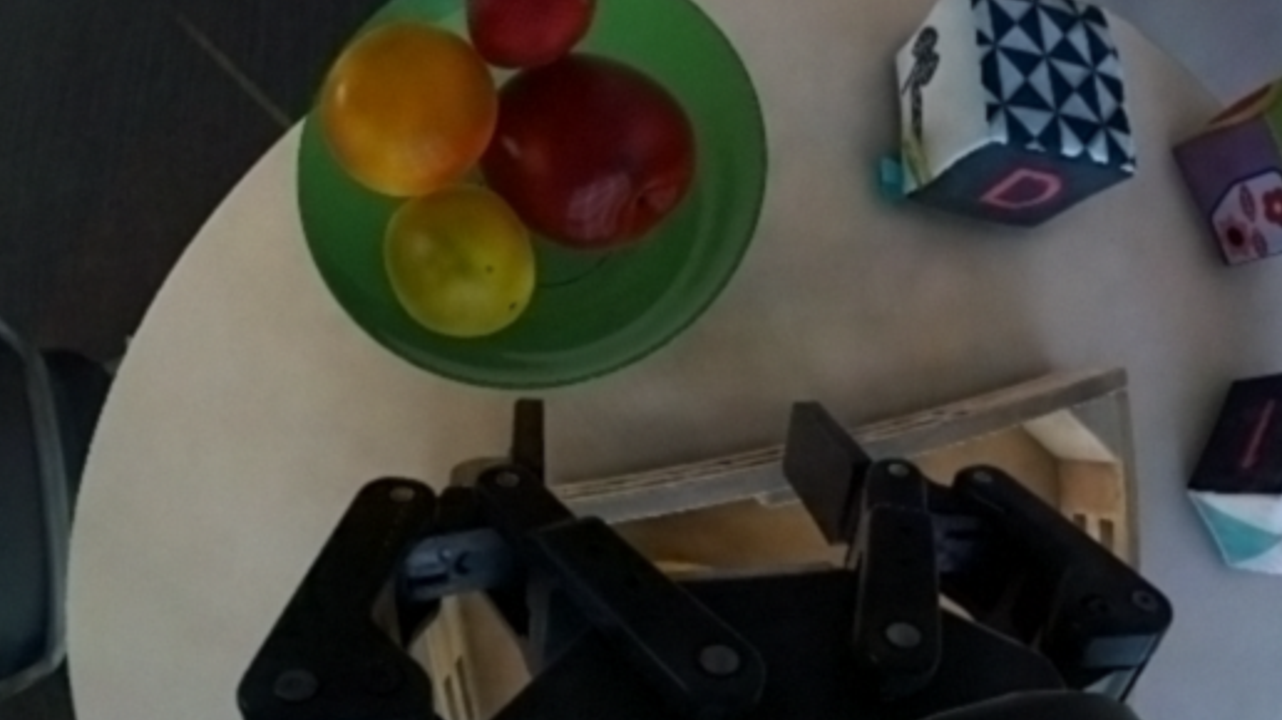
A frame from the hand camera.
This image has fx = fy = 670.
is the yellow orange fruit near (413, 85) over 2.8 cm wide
yes
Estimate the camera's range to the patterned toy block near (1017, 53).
19.7 cm
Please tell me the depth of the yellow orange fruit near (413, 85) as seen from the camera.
19.1 cm
